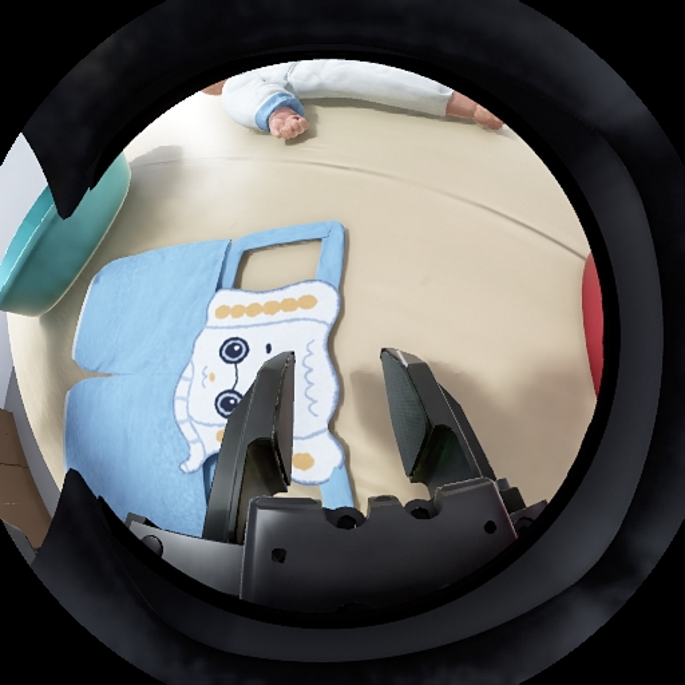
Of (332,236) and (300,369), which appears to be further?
(332,236)

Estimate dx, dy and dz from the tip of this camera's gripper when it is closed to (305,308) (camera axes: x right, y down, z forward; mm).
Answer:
(-19, -25, 37)

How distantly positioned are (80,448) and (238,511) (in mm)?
224

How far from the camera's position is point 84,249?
18.7cm

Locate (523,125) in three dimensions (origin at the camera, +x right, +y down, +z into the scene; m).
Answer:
(0.011, -0.013, 0.009)

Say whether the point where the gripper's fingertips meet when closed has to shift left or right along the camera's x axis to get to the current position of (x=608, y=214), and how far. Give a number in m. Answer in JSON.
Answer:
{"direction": "right", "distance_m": 0.017}

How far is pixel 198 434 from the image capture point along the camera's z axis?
0.127 metres

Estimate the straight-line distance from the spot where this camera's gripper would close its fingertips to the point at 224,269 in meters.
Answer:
0.110

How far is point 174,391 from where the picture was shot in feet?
0.444

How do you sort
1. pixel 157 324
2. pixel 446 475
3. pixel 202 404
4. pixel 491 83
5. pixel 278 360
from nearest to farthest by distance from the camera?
pixel 491 83
pixel 446 475
pixel 278 360
pixel 202 404
pixel 157 324

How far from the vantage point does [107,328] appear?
0.524 ft

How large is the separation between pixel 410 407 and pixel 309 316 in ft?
0.289

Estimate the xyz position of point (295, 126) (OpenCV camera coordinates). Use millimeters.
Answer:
(-47, -213, 198)

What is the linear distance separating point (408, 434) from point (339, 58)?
0.080 metres

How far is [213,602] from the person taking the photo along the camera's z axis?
0.009 meters

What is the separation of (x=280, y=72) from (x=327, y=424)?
0.382 metres

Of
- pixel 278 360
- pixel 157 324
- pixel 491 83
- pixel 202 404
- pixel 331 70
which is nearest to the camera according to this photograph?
pixel 491 83

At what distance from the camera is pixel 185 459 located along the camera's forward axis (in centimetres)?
12.4

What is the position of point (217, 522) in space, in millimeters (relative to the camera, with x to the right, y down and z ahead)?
(-26, 37, 42)

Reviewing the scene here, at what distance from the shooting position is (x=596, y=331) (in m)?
0.113

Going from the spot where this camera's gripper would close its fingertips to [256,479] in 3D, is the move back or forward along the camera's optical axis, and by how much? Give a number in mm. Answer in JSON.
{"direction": "back", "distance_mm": 55}

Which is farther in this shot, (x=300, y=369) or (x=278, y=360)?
(x=300, y=369)

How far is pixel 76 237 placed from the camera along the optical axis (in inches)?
6.57

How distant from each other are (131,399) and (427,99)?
14.95 inches

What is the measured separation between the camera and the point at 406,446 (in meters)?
0.076

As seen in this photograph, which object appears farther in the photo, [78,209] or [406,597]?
[78,209]

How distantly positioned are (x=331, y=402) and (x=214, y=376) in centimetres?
6.7
